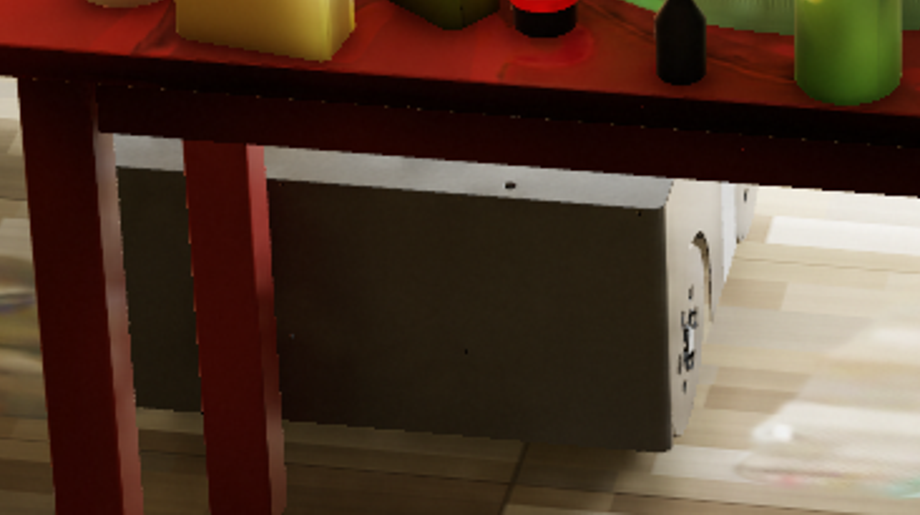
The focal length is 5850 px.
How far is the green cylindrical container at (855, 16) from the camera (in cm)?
445.7
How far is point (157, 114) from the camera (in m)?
4.674
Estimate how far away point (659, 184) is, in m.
5.293
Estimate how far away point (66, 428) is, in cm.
482.1
